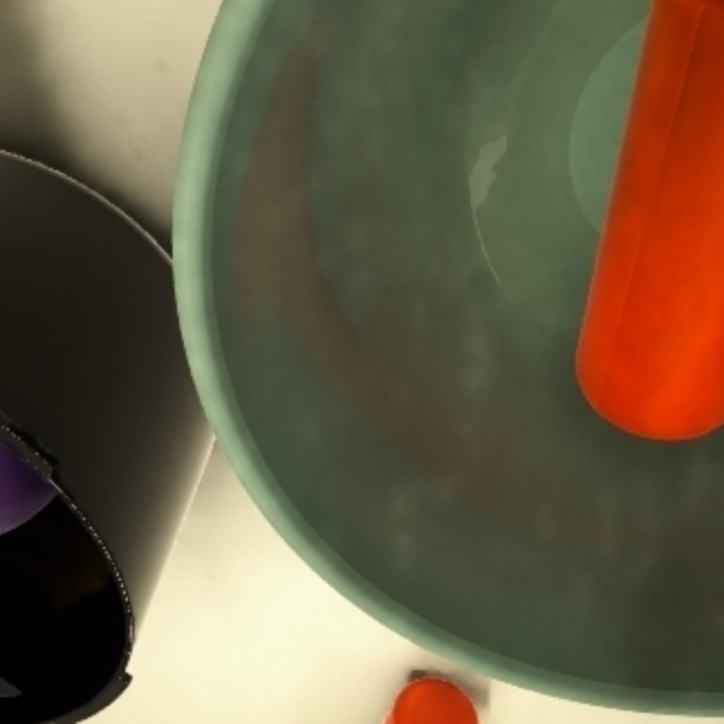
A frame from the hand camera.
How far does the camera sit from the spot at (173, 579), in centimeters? 30.3 cm.
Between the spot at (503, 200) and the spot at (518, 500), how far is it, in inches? 2.4 in.
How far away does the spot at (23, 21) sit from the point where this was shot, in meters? 0.204 m.
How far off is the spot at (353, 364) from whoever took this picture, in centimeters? 16.6 cm.
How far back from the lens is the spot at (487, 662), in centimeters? 16.8 cm.
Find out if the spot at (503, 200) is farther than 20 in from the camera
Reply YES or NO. NO.
